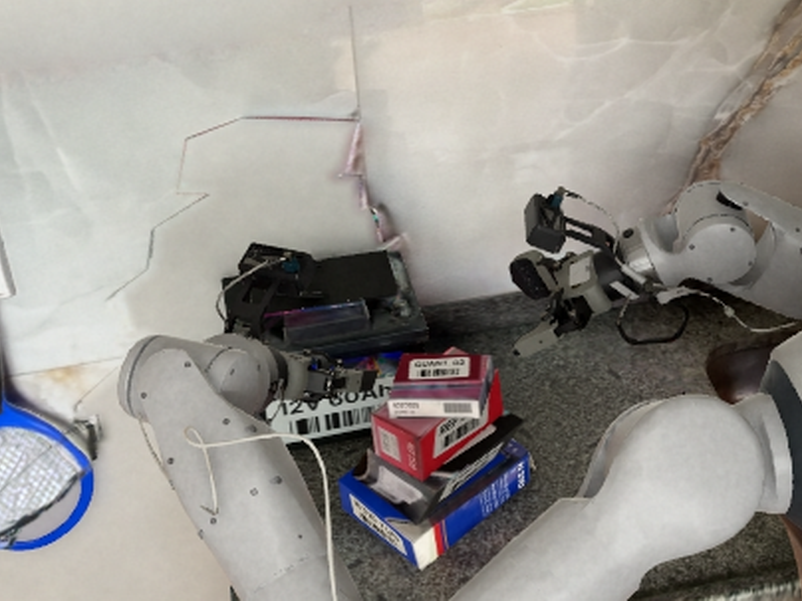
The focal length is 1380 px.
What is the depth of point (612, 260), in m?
1.467
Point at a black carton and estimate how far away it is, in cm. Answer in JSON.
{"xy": [487, 443], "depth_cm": 154.9}
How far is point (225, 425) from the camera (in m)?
1.097
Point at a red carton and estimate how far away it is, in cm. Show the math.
Position in the image: (423, 451)
Edge pixels: (375, 450), (503, 410)
Span in the image = √((503 - 375)² + (450 - 410)²) = 134 px
Real span ≈ 15.6 cm
Depth = focal length × real span / span in the image = 1380 × 15.6 / 134 = 160.7 cm
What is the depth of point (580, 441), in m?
1.693
